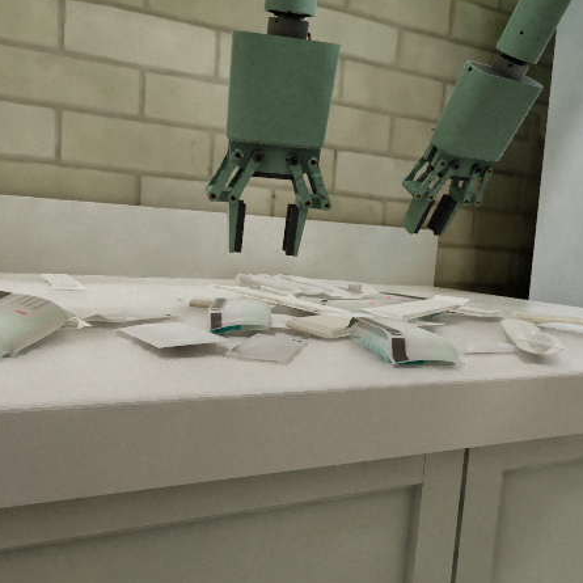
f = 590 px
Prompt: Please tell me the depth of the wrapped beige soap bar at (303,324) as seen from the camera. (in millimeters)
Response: 395 millimetres.

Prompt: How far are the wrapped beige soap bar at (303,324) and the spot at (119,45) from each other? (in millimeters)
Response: 576 millimetres.

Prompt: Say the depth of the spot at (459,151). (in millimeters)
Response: 687 millimetres.

